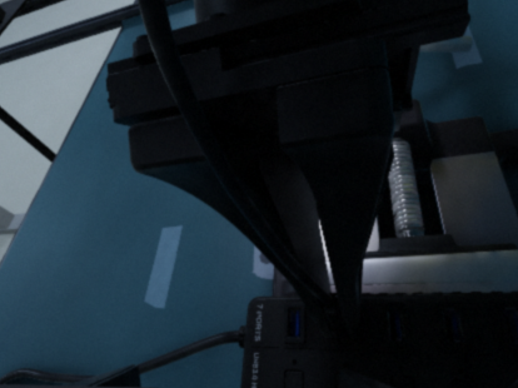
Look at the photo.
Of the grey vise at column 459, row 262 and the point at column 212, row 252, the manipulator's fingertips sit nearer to the grey vise at column 459, row 262.
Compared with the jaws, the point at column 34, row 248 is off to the left.
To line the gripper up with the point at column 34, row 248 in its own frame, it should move 19.1 cm to the left and 7.3 cm down.
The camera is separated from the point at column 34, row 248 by 35.2 cm.
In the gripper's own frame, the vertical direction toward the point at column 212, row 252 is down.
